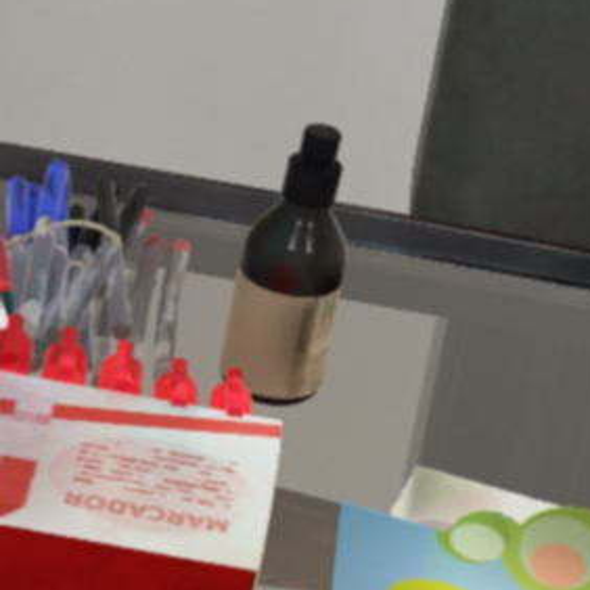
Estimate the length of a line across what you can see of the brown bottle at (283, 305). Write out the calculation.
Physical span ≈ 7.1 cm
Opposite edges: (263, 403), (303, 209)
Apparent span = √((303 - 263)² + (403 - 209)²) = 198 px
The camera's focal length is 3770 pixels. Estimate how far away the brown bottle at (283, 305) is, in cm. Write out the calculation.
Distance from the camera = focal length · physical span / apparent span = 3770 · 7.1 / 198 = 135.2 cm
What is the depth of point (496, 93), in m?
1.641
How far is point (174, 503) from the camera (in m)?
1.140
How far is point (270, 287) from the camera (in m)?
1.287
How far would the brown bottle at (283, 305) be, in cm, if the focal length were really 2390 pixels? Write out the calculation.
Distance from the camera = focal length · physical span / apparent span = 2390 · 7.1 / 198 = 85.7 cm
